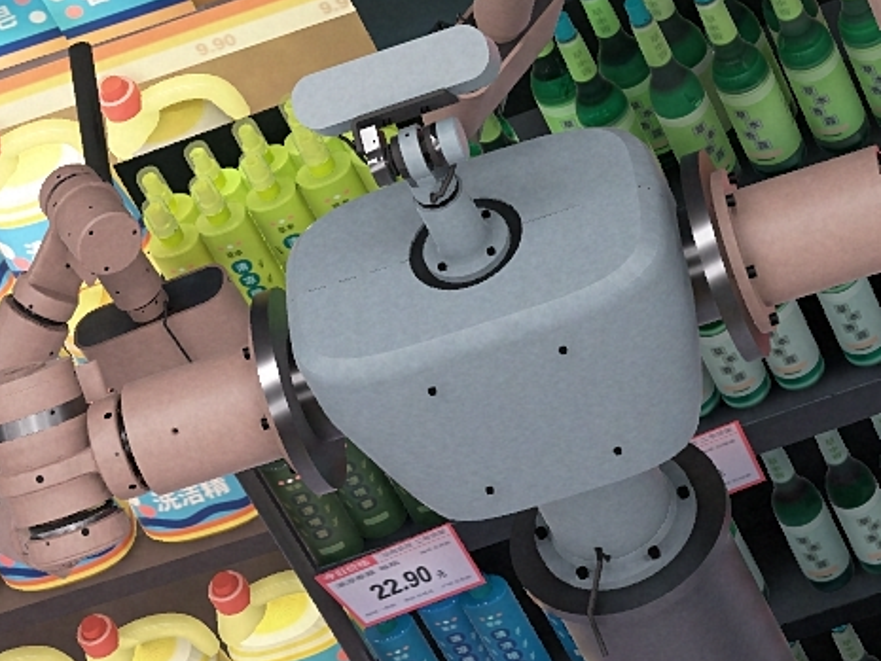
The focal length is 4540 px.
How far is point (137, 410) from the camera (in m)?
3.552
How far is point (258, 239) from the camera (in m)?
4.116
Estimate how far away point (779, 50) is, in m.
4.001
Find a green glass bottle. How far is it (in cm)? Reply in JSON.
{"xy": [832, 108], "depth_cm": 403.1}
